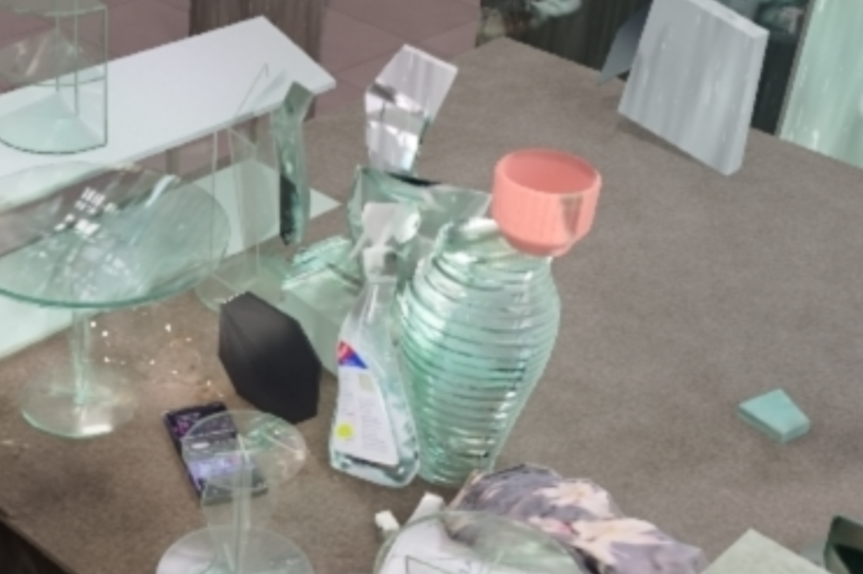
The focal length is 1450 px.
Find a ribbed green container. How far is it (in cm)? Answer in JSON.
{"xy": [458, 299], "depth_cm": 138.9}
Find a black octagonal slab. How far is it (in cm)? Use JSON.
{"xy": [276, 339], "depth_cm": 153.7}
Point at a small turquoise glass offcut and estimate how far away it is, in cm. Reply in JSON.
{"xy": [784, 423], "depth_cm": 162.0}
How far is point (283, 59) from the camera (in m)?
1.936
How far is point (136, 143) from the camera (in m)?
1.701
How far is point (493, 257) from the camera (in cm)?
139.8
